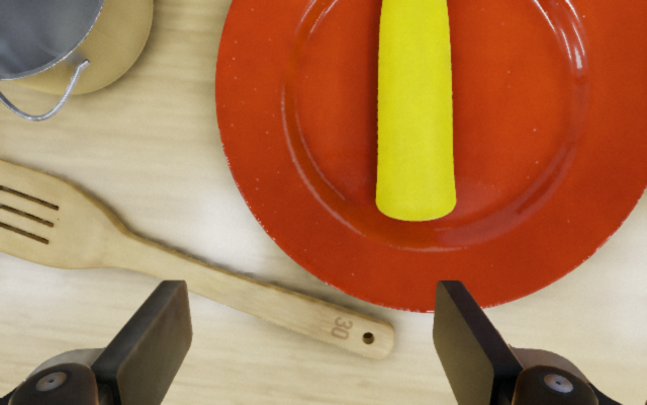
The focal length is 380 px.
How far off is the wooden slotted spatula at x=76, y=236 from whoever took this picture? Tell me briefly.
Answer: The distance between the lens and the wooden slotted spatula at x=76, y=236 is 0.25 m.
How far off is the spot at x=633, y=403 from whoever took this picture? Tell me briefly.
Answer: The distance between the lens and the spot at x=633, y=403 is 0.24 m.
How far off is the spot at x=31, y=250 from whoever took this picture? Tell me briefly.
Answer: The distance between the lens and the spot at x=31, y=250 is 0.25 m.
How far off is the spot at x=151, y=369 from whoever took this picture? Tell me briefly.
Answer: The distance between the lens and the spot at x=151, y=369 is 0.09 m.
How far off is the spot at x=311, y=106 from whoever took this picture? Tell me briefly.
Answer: The distance between the lens and the spot at x=311, y=106 is 0.24 m.
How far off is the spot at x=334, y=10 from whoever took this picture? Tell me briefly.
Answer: The distance between the lens and the spot at x=334, y=10 is 0.23 m.
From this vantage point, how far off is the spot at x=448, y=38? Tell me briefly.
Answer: In camera coordinates, the spot at x=448, y=38 has a depth of 0.21 m.
